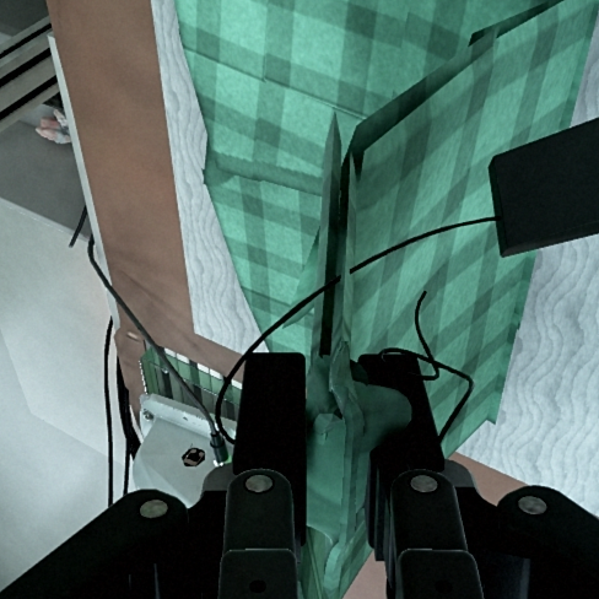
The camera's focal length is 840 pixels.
Along the camera's viewing axis, point 161,174 is 65.3 cm out.
From the viewpoint of this photo, point 378,157 is 21.1 cm away.
Seen from the camera, of point 254,464 and point 468,316 the further one is point 468,316.
The camera depth at point 219,147 is 45.9 cm.
